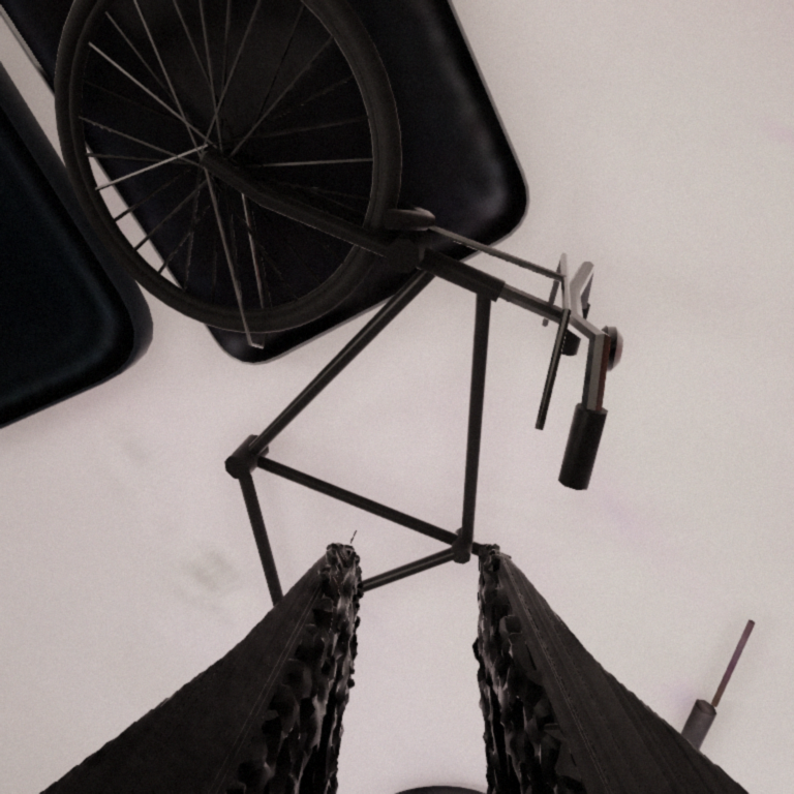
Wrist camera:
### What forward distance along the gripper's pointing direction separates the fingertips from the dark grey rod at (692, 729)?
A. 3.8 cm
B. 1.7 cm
A. 3.8 cm

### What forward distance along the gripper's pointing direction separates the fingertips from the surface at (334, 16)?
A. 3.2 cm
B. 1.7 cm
A. 3.2 cm

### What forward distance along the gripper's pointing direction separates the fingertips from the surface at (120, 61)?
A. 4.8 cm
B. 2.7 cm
A. 4.8 cm

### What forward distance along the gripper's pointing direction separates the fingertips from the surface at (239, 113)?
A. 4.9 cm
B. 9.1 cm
A. 4.9 cm

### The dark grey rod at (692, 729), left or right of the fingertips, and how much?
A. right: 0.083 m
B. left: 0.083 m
A. right: 0.083 m

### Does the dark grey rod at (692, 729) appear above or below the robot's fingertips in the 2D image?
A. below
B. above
A. below

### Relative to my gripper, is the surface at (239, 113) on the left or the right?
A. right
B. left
B. left

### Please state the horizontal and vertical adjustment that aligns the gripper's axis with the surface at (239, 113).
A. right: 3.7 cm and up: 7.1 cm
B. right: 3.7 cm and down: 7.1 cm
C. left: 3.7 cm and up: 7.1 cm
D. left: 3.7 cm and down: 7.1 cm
C. left: 3.7 cm and up: 7.1 cm

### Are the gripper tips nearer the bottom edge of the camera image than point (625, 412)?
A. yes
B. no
A. yes

